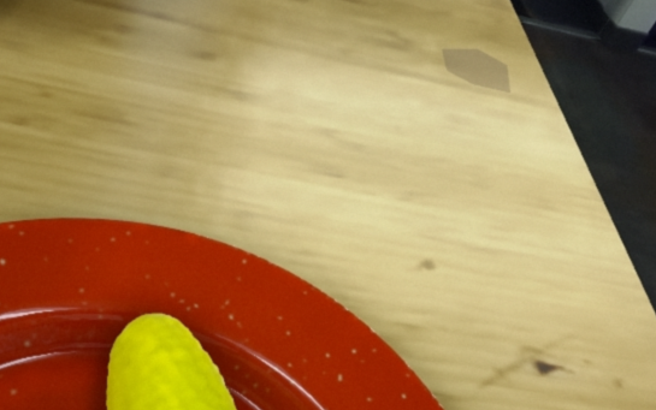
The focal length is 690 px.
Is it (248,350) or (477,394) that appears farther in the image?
(477,394)

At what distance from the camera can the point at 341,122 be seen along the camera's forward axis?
1.289ft

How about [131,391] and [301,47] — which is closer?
[131,391]

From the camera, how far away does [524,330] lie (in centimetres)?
32.4

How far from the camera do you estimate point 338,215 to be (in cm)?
33.9

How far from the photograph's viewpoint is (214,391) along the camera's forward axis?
0.700ft

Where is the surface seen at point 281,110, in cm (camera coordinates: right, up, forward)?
(-2.6, 5.3, 38.4)

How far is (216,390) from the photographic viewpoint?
21.5 centimetres

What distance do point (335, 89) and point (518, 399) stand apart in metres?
0.21

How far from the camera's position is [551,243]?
0.37m

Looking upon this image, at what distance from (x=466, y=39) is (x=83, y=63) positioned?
27.9 cm

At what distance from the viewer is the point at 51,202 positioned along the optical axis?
290 millimetres

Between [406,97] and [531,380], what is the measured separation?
194mm

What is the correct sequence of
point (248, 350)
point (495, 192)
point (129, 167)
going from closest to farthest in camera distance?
point (248, 350)
point (129, 167)
point (495, 192)

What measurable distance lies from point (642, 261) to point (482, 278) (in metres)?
1.64

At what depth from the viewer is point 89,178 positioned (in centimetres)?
30.6

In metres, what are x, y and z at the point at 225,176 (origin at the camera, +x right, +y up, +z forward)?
(-0.050, 0.014, 0.334)

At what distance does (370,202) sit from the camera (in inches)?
13.88

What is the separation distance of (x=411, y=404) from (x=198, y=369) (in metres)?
0.08

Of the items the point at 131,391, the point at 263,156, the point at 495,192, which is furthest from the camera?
the point at 495,192

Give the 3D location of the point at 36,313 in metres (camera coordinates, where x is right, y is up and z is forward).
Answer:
(-0.101, -0.038, 0.237)

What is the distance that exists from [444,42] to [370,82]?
96 mm

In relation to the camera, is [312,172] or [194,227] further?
[312,172]
